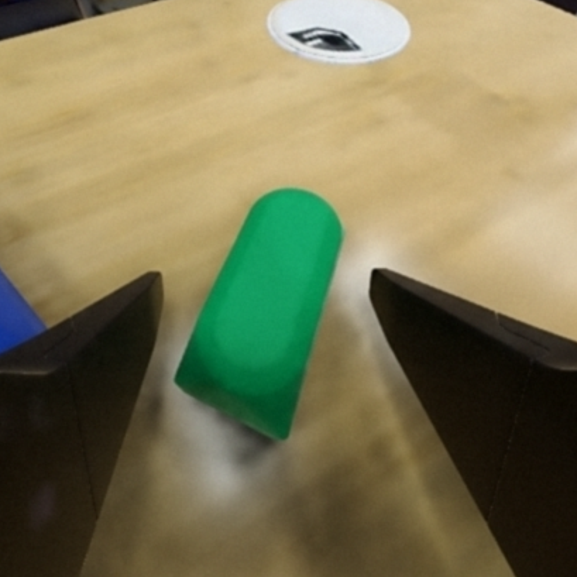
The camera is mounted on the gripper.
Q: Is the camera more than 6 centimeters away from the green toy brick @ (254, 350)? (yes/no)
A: yes
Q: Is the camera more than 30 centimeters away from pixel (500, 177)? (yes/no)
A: no
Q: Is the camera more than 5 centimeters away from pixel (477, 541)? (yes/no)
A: yes
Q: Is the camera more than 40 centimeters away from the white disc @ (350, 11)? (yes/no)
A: no
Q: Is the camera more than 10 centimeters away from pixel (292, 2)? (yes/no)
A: yes
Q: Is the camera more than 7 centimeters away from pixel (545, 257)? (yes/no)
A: yes
